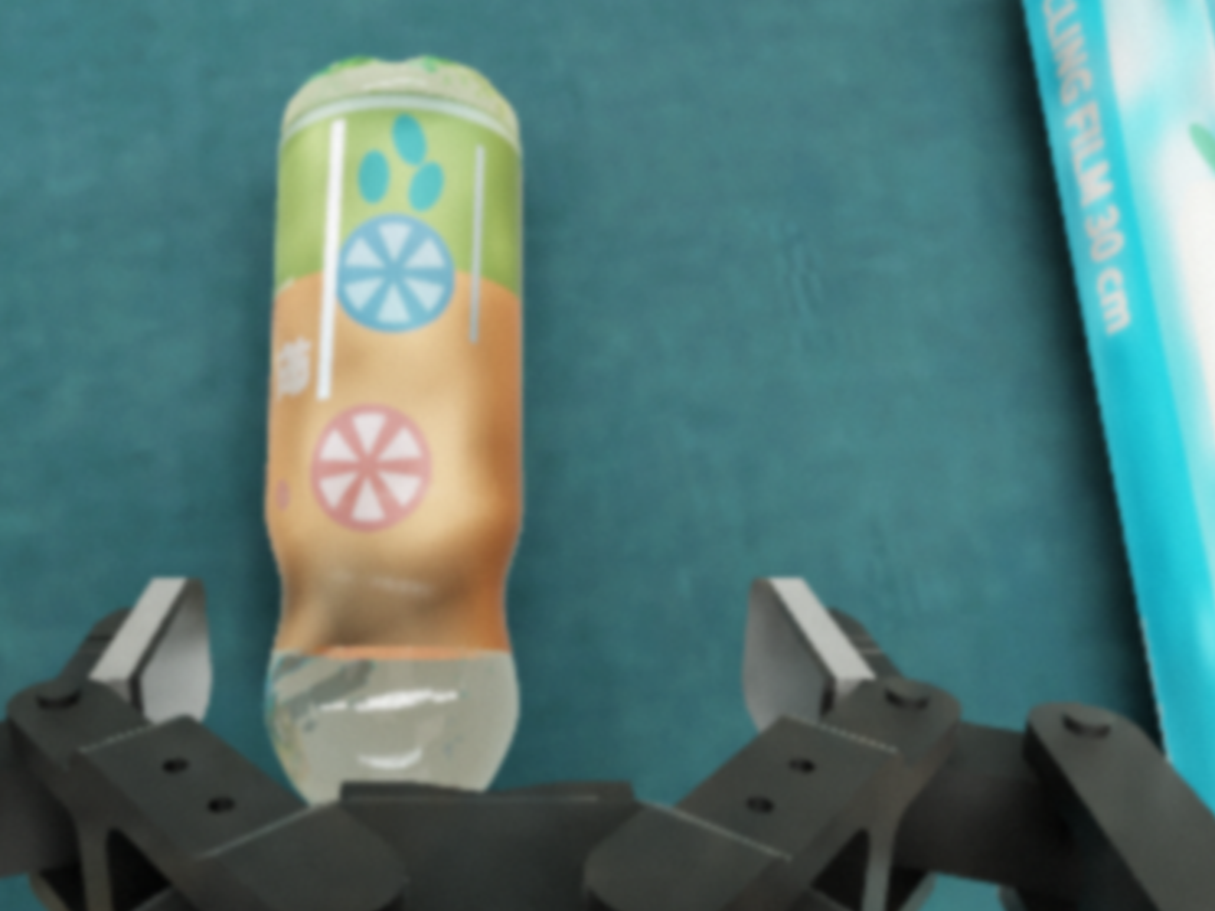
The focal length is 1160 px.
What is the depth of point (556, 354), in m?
0.32
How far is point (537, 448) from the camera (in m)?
0.31
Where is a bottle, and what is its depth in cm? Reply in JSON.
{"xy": [419, 677], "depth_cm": 24.3}
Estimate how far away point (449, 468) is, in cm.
25.1
